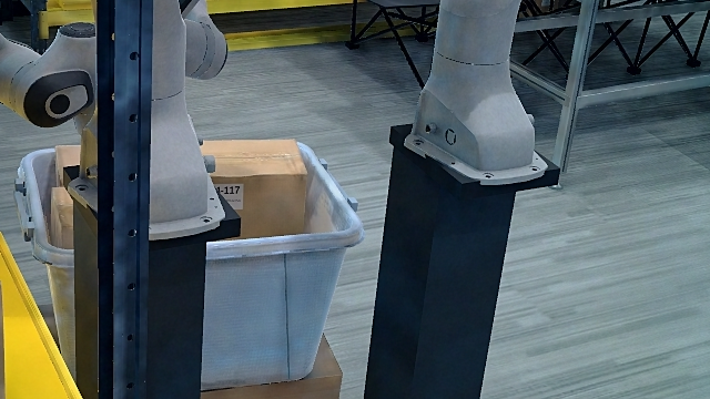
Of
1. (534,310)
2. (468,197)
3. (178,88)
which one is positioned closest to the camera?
(178,88)

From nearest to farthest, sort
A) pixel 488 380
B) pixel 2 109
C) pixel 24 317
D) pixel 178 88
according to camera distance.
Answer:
pixel 24 317
pixel 178 88
pixel 488 380
pixel 2 109

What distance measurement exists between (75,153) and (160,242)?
3.002 ft

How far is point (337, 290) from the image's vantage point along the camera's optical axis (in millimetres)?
2948

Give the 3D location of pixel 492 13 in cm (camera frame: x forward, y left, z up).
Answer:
(162.4, -19.0, 25.8)

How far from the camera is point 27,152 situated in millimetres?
3485

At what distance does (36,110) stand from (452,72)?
2.041ft

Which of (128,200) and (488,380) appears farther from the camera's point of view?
(488,380)

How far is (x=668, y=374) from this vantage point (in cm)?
275.4

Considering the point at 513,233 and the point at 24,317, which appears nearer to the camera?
the point at 24,317

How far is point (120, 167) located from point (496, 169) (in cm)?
84.1

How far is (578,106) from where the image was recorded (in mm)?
3487

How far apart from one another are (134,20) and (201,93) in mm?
3194

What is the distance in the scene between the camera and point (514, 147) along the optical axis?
64.95 inches

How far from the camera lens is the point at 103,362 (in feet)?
3.373

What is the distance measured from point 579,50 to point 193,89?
1372mm

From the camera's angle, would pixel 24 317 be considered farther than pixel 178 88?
No

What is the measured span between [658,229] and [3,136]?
198.4 centimetres

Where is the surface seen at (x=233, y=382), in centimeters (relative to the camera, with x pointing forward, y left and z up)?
(223.0, 23.2, -35.0)

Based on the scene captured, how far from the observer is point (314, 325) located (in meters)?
2.217

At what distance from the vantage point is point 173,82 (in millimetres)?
1443

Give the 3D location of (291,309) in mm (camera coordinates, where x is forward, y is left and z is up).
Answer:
(2178, 119, -206)

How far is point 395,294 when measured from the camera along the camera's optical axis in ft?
6.119
